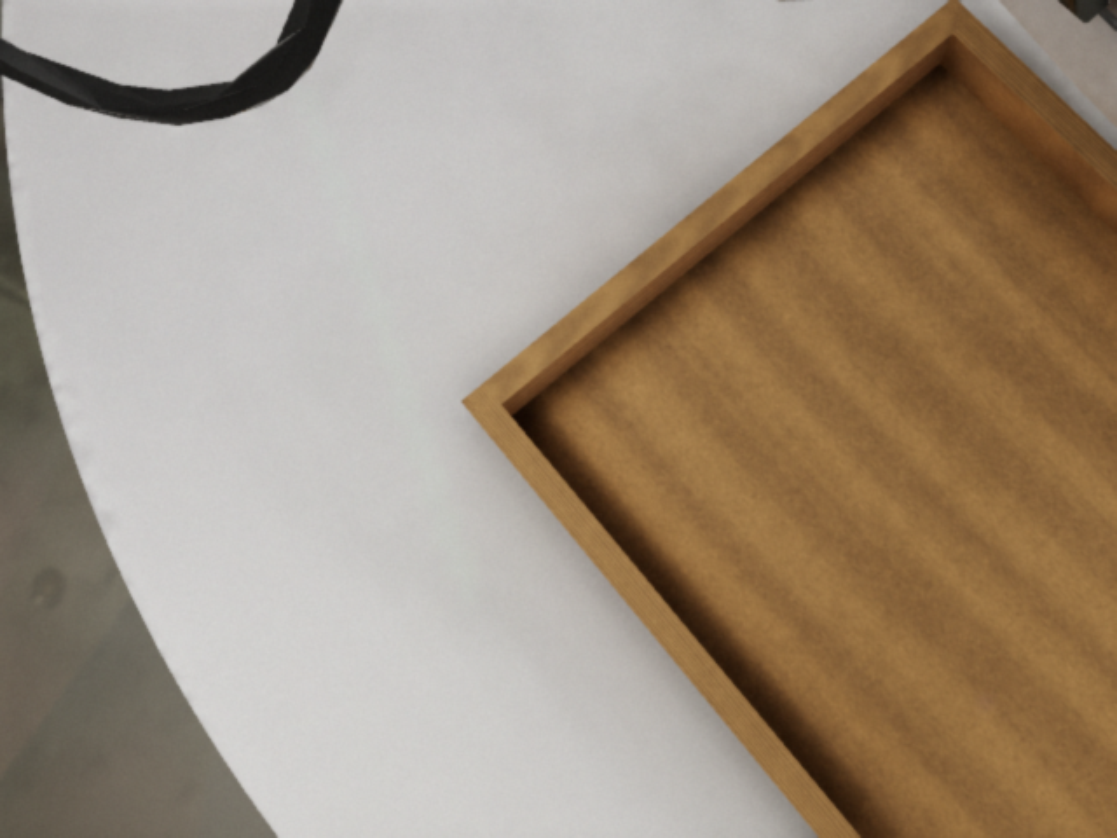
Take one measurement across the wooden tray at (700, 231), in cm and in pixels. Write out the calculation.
Physical size ≈ 17.2 cm
Edges: (495, 400), (969, 12)
Apparent size = √((969 − 495)² + (400 − 12)²) = 613 px
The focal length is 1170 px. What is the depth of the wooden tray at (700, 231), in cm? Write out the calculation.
Distance = focal length × physical size ÷ apparent size = 1170 × 17.2 ÷ 613 = 32.8 cm
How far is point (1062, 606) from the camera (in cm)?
31.0
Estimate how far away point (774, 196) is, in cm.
33.8
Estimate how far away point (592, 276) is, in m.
0.351
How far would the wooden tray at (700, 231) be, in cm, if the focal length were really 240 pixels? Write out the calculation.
Distance = focal length × physical size ÷ apparent size = 240 × 17.2 ÷ 613 = 6.7 cm
